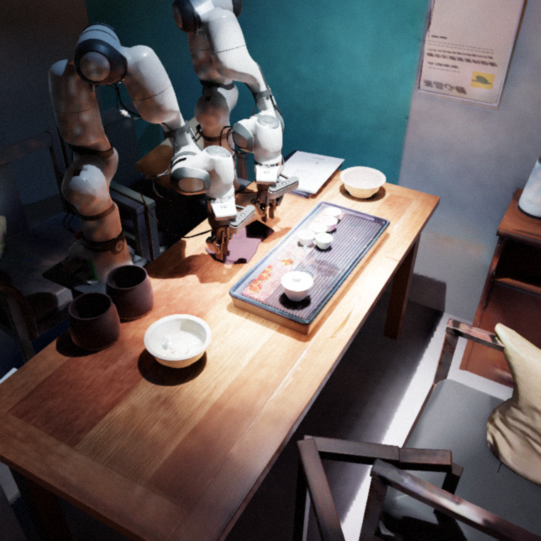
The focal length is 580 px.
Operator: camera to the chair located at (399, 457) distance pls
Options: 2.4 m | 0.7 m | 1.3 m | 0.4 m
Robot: 1.3 m
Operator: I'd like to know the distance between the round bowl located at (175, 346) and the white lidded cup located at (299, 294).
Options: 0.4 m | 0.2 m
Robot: 0.4 m
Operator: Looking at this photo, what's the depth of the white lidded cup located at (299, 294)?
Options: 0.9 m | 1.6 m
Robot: 1.6 m
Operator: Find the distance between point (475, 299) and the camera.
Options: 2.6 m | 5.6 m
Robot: 2.6 m
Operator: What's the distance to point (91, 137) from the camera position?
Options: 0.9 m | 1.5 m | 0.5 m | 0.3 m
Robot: 1.5 m
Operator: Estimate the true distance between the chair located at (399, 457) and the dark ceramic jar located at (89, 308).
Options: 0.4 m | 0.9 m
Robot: 0.9 m
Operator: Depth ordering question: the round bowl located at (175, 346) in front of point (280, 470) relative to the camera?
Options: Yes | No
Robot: Yes
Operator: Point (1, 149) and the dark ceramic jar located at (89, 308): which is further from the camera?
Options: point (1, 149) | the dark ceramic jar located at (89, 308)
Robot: point (1, 149)
